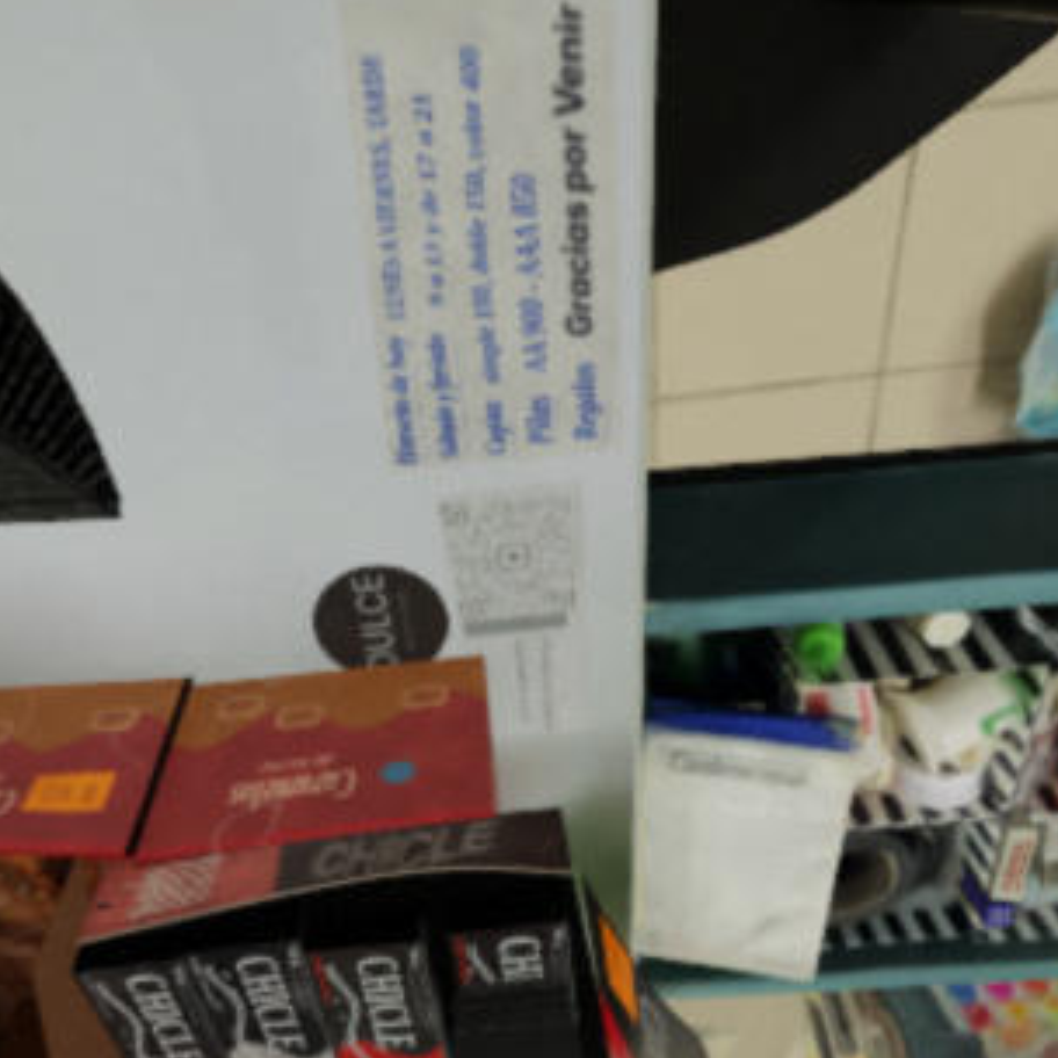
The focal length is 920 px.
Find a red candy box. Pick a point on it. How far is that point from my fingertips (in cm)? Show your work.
Where the fingertips would meet: pixel (111, 805), depth ≈ 18.8 cm
Red candy box: pixel (234, 753), depth ≈ 30.2 cm
Ahead = object depth - fingertip depth = 30.2 - 18.8 = 11.4 cm
Right of the fingertips ≈ -0.3 cm
Down from the fingertips ≈ 0.2 cm
Distance = √(ahead² + right² + down²) = √(11.4² + (-0.3)² + 0.2²) = 11.4 cm
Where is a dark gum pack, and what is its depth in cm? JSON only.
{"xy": [158, 1007], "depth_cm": 26.3}
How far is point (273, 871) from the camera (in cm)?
25.1
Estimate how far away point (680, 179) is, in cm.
101.6
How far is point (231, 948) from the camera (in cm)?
25.0
